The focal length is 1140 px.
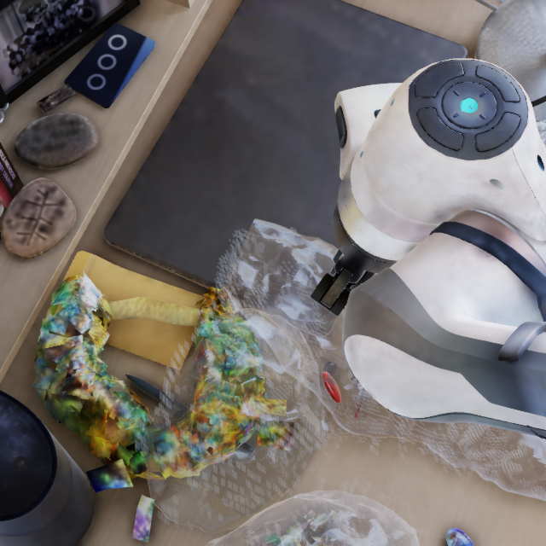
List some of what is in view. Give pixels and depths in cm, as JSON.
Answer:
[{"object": "pinkish-brown oval disc", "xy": [42, 212], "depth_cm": 114.0}, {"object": "grey flat stone", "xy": [60, 147], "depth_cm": 116.4}, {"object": "blue rectangular card", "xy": [108, 78], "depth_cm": 120.3}, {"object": "multicoloured wreath", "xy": [224, 392], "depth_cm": 97.6}]

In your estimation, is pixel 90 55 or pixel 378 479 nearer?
pixel 378 479

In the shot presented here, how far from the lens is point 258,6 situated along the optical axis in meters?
1.228

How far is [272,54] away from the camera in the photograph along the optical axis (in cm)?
120.3

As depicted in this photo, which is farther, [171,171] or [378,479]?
[171,171]

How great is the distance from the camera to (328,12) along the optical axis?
4.001 feet

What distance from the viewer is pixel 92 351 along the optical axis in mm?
1056

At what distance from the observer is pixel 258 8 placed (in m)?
1.227

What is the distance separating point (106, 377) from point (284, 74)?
374 mm

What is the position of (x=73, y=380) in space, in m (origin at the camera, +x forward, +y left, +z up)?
(1.026, 0.179, -0.096)

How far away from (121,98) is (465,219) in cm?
59.0

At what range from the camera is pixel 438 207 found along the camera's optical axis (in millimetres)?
704

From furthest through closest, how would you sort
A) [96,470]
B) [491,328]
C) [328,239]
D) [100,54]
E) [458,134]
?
[100,54] > [328,239] > [96,470] > [458,134] > [491,328]

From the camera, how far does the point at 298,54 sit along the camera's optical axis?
47.27 inches

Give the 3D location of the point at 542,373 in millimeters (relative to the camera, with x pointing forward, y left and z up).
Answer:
(565, -133, -50)

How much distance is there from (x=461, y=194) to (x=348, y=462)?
0.422m

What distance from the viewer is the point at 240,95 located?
1.184 meters

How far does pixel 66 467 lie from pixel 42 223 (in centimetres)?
29.8
